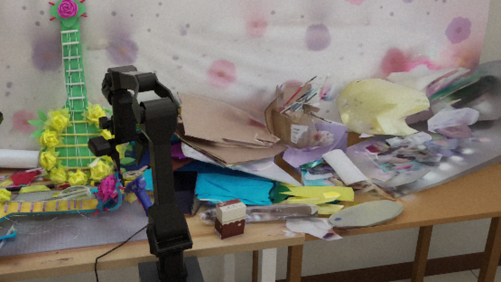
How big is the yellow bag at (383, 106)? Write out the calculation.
Physical size ≈ 28.5 cm
Opposite edges: (336, 105), (427, 108)
Size in the image = √((427 − 336)² + (108 − 105)²) = 91 px
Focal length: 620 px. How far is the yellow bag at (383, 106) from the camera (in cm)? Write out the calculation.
Distance from the camera = focal length × physical size ÷ size in the image = 620 × 28.5 ÷ 91 = 194.2 cm
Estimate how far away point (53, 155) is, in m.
1.799
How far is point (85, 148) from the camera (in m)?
1.814
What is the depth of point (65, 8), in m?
1.758
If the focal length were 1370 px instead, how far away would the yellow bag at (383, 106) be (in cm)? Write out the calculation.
Distance from the camera = focal length × physical size ÷ size in the image = 1370 × 28.5 ÷ 91 = 429.1 cm
